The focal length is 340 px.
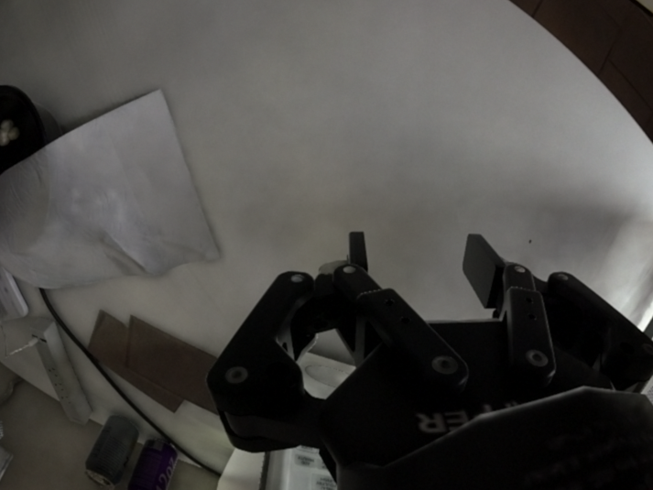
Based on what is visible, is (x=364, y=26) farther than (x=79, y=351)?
No

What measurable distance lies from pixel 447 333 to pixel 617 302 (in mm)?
438

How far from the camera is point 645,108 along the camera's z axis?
33.24 inches

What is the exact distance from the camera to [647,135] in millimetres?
883

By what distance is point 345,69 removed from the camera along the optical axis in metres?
0.266

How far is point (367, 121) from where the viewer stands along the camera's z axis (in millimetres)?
284

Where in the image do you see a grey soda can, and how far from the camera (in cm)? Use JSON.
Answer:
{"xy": [114, 432], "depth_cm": 42.6}

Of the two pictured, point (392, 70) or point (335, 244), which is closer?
point (392, 70)

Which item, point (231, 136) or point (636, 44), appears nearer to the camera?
point (231, 136)

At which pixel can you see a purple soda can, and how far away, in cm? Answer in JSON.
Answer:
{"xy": [162, 458], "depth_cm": 45.0}

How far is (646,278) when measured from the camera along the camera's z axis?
0.325m

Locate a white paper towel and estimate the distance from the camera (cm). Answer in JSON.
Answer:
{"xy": [91, 237], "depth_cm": 30.9}

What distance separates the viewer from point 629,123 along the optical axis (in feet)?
0.833

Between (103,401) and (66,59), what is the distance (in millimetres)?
504

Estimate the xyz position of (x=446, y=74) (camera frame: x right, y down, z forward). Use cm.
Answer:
(9.9, -15.0, 26.2)

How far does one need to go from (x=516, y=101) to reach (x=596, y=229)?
179 millimetres

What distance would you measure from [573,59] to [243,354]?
367 millimetres

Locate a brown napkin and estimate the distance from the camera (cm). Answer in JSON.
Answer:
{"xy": [112, 338], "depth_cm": 39.3}

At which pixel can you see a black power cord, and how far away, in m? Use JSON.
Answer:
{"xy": [106, 377], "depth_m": 0.420}

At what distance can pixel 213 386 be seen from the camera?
74mm

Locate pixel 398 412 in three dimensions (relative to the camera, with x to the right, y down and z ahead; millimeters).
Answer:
(15, 37, 68)

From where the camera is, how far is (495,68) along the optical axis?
255 mm

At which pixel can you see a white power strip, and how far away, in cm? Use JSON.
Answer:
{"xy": [52, 357], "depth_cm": 38.1}
